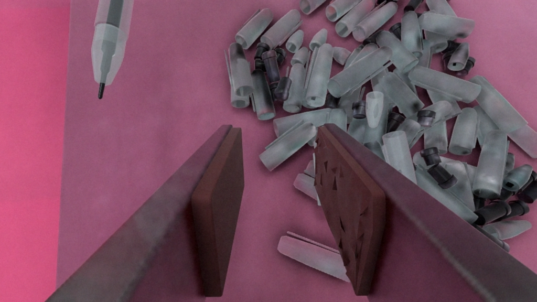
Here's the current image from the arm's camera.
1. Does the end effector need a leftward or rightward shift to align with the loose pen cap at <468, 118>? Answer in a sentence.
To reach the loose pen cap at <468, 118>, the hand has to go right.
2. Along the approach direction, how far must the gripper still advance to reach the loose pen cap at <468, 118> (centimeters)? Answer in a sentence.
Along the tool axis, the loose pen cap at <468, 118> sits beyond the tool tip by 6.4 cm.
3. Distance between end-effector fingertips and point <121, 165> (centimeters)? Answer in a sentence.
Point <121, 165> sits 10.0 cm from the gripper's fingertips.
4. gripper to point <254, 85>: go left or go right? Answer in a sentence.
The lateral correction needed for point <254, 85> is to the left.
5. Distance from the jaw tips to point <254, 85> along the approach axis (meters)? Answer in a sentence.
The axial distance from the jaws to point <254, 85> is 0.070 m.
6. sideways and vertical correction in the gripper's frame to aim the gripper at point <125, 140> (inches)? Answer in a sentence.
The alignment correction needed for point <125, 140> in gripper coordinates is 3.3 in left and 0.4 in down.
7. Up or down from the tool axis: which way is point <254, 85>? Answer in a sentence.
In gripper coordinates, the vertical direction toward point <254, 85> is up.
